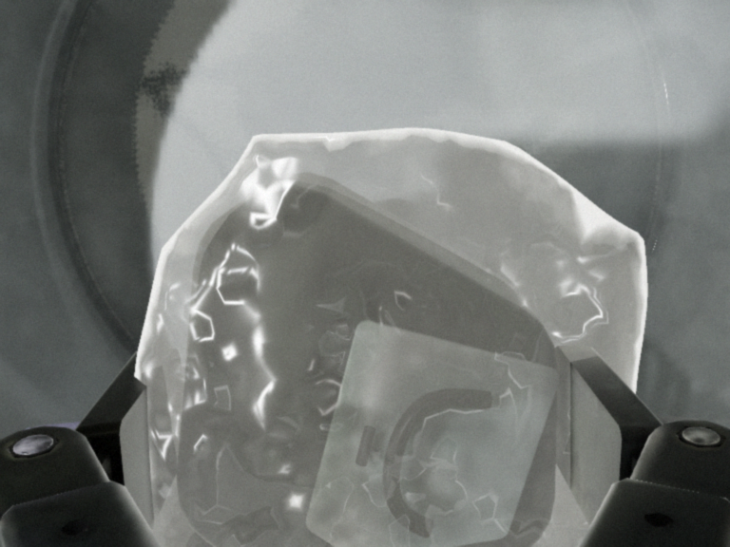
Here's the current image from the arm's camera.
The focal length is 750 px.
Going by depth from the camera, is the point at [574, 462] the nearer one relative to the point at [698, 238]? Yes
In this photo, does the point at [706, 122] lie less than 10 cm from the point the shot was taken from? No
50 cm — is the point at [485, 120] closer than that to the camera? Yes
Depth to the point at [474, 54], please. [centimetres] Just the number. 20.4
The point at [698, 238] to the point at [150, 148], how far in centimetres? Just the number. 15.2
